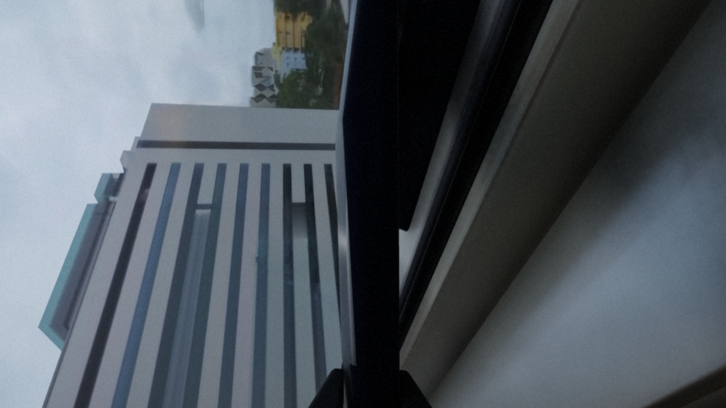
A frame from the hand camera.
Can you tell how far the spot at pixel (x=573, y=213) is from the camera?
1: 5 inches
2: 34 inches
3: 9 inches
4: 18 inches
1
How much distance separates the camera from the spot at pixel (x=566, y=401)?
1: 5 inches
2: 3 inches
3: 9 inches
1
what depth is the spot at pixel (x=440, y=41) at
1: 3 inches
2: 4 inches
2
Let me know the depth of the spot at pixel (x=461, y=124).
1: 9 inches
2: 4 inches
2
How far does the spot at pixel (x=377, y=128) lie from the point of view of this shot?
1: 2 inches
2: 4 inches
3: 6 inches
4: 1 inch
2
Work out how far the spot at pixel (x=660, y=120) is from the camera's viewpoint.
1: 4 inches
2: 7 inches
1
For this image, is the spot at pixel (x=424, y=57) less than 9 inches away from the camera?
1: No
2: Yes
2
